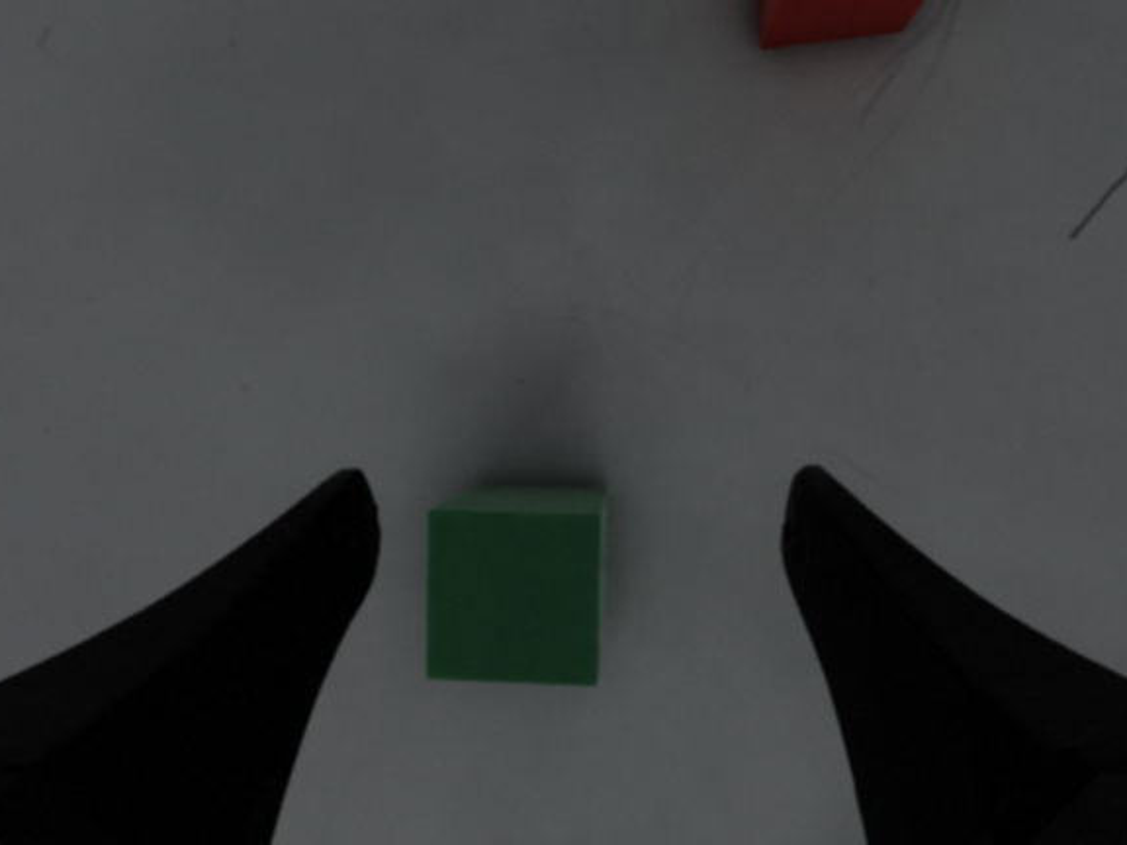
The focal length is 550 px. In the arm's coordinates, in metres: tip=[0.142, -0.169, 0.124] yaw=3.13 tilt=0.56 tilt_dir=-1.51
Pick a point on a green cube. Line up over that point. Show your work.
Green cube: at (499, 583)
Spot straight below the gripper: (600, 468)
Offset right in the image ≈ -0.027 m
Offset up in the image ≈ -0.027 m
Image right, in the arm's axes = (cos(yaw), sin(yaw)) = (cos(3.13), sin(3.13)) = (-1.000, 0.012)
Image up, in the arm's axes = (-sin(yaw), cos(yaw)) = (-0.012, -1.000)
Move = offset right · image right + offset up · image up = -0.027 · (-1.000, 0.012) + (-0.027) · (-0.012, -1.000) = (0.027, 0.027) m
Target = tip + move = (0.142, -0.169) + (0.027, 0.027) = (0.169, -0.142) m
Length of the move = √(0.027² + 0.027²) = 0.038 m
Lined up to begin with (within 0.02 m)? 0.038 ≥ 0.02, so no
